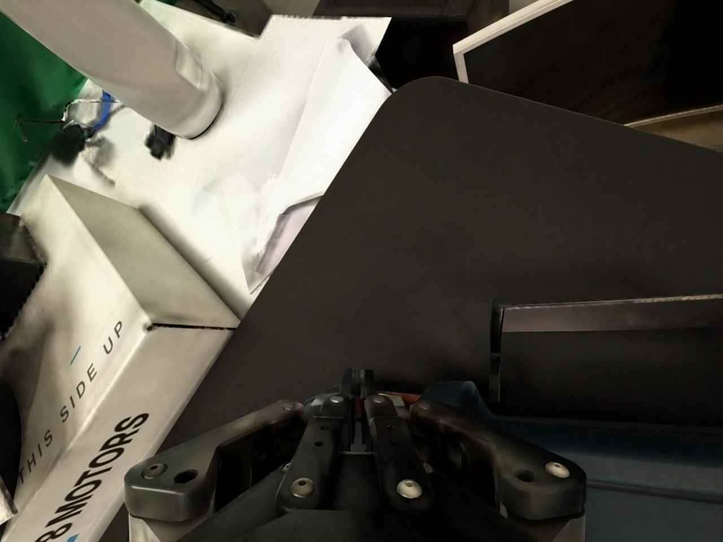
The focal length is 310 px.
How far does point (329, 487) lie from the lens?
0.251 feet

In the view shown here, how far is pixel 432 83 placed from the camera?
0.30 meters

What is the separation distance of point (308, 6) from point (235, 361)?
1.53 metres

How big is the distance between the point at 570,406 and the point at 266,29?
0.58 metres

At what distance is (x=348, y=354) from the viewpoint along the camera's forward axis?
0.27 m

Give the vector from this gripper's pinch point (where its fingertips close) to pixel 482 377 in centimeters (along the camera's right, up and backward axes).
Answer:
(8.8, -1.1, -5.1)

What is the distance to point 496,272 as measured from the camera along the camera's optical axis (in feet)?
0.78

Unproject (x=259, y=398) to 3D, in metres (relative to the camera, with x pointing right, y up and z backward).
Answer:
(-0.097, -0.122, -0.299)

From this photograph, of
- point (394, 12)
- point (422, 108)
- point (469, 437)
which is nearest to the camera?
point (469, 437)

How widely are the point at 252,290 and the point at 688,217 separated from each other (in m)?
0.37

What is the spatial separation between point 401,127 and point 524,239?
0.510ft

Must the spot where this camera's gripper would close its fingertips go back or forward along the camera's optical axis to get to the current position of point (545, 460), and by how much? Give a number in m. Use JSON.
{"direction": "back", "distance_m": 0.084}

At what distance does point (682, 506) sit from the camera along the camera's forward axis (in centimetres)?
11.9

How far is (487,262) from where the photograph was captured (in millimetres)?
242

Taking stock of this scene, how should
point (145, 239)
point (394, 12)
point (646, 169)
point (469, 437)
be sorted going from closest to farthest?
point (469, 437), point (646, 169), point (145, 239), point (394, 12)

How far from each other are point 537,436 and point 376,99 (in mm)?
315

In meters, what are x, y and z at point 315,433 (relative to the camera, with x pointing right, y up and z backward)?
(-0.014, -0.050, -0.097)

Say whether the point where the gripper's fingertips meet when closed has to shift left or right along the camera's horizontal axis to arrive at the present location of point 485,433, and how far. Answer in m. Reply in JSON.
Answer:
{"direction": "right", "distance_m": 0.043}

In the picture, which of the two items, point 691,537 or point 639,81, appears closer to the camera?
point 691,537

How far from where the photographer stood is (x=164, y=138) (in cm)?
49.8

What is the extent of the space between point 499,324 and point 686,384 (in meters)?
0.12

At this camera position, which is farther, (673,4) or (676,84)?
(676,84)

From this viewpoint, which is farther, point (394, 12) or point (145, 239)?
point (394, 12)

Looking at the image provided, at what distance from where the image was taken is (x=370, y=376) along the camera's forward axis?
0.17 metres

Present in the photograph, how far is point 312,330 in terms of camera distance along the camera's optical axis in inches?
11.47

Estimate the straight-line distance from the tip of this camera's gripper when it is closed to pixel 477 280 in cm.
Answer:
12.7

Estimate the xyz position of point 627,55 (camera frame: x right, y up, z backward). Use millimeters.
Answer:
(499, 405, -590)
